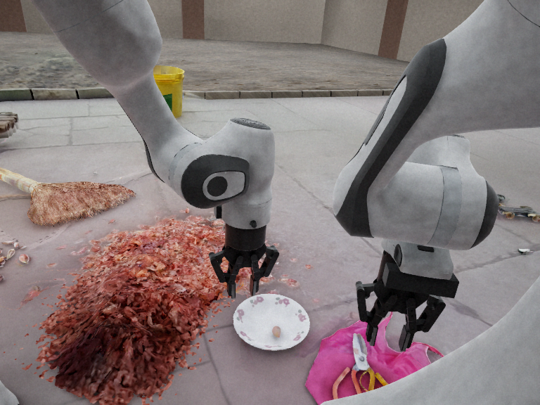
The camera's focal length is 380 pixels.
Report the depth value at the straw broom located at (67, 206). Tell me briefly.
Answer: Its depth is about 110.3cm.
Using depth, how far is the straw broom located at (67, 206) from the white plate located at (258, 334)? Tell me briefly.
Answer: The distance is about 71.0cm.
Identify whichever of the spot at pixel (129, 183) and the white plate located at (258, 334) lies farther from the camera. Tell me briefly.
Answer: Probably the spot at pixel (129, 183).
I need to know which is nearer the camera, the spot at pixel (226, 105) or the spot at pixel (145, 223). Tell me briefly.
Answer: The nearer one is the spot at pixel (145, 223).
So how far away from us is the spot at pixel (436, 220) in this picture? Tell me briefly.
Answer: Depth: 41.1cm.
